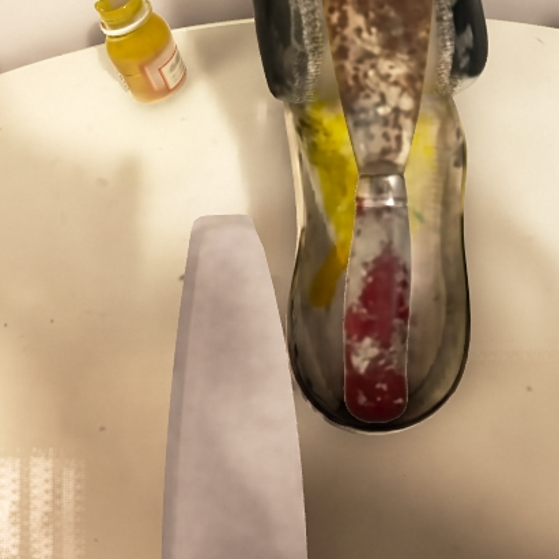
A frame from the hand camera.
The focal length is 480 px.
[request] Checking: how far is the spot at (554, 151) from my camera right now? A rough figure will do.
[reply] ~0.26m
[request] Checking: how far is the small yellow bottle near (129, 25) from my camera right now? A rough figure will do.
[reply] ~0.24m
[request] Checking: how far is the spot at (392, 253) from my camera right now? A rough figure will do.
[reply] ~0.16m
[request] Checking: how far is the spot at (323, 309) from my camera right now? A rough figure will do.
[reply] ~0.21m
